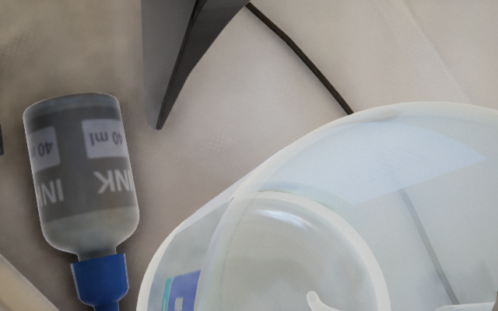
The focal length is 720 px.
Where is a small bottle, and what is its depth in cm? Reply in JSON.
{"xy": [70, 133], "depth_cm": 25.6}
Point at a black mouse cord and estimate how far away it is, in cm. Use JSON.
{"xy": [264, 19], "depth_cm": 32.0}
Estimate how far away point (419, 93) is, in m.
0.335
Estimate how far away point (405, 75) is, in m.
0.335
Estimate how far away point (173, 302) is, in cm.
17.8
